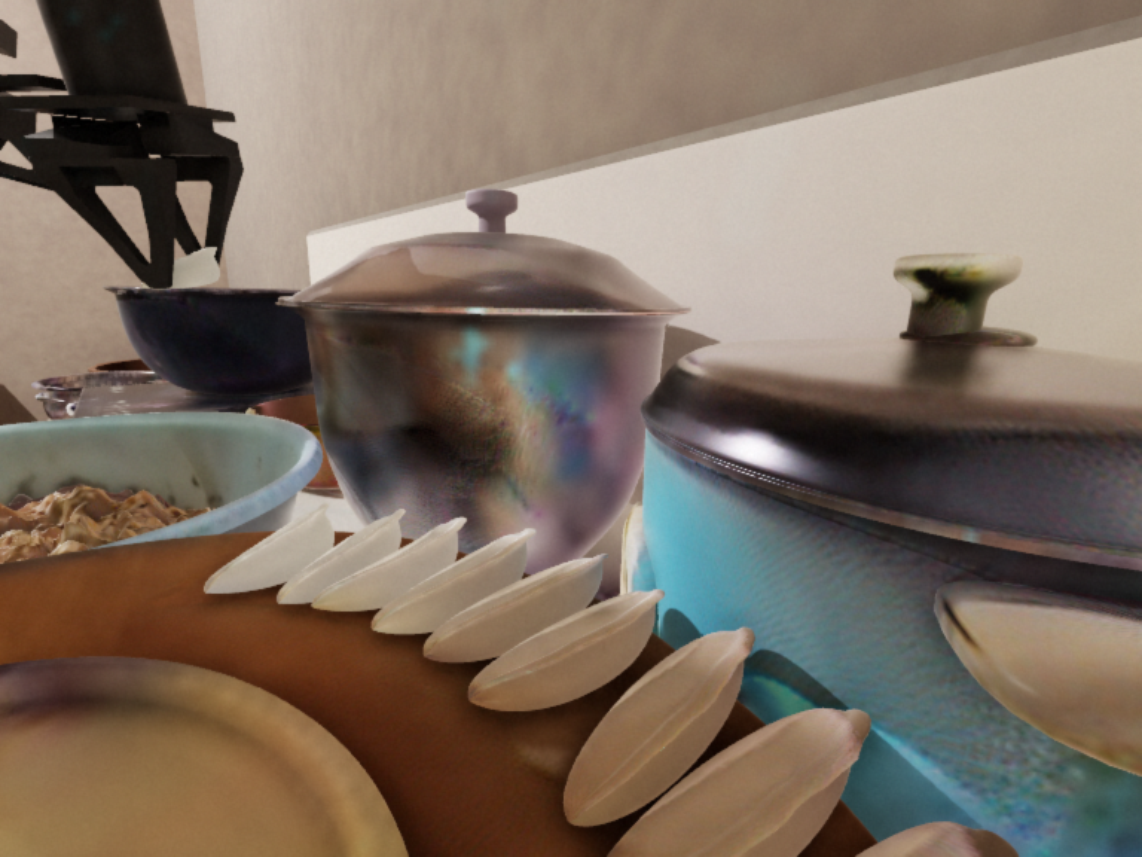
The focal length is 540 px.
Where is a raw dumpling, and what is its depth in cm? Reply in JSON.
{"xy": [197, 270], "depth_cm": 35.6}
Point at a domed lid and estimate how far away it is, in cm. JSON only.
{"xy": [599, 286], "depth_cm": 37.0}
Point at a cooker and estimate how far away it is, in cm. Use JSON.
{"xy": [939, 397], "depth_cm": 14.4}
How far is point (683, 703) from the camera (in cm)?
12.8
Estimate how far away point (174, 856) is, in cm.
10.5
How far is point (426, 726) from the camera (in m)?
0.143
